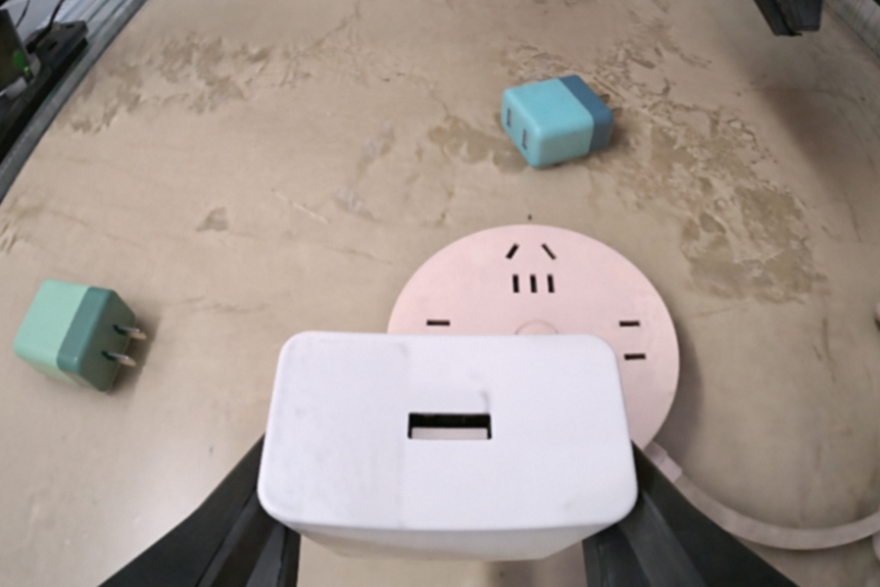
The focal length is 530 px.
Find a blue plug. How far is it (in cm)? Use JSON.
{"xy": [557, 126], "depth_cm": 24.4}
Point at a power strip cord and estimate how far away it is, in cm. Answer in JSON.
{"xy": [830, 535], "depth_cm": 12.0}
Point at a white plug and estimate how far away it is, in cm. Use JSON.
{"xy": [484, 475], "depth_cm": 6.7}
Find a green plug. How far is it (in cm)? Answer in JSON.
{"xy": [82, 340], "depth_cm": 17.8}
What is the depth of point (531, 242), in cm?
19.5
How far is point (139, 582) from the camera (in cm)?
4.7
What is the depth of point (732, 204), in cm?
24.0
